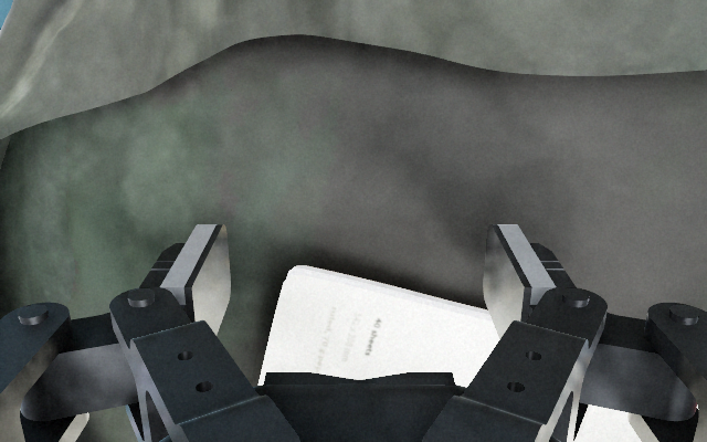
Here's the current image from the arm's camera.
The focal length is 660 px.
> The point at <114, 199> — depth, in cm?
That's 18.6 cm.
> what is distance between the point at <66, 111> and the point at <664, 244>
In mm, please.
Around 158 mm, point to point.
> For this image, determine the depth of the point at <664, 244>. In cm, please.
I'd say 18.4 cm.
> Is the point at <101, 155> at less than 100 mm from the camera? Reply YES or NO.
NO
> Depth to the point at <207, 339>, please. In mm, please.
106 mm from the camera.
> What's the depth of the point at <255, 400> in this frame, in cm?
8.8 cm.
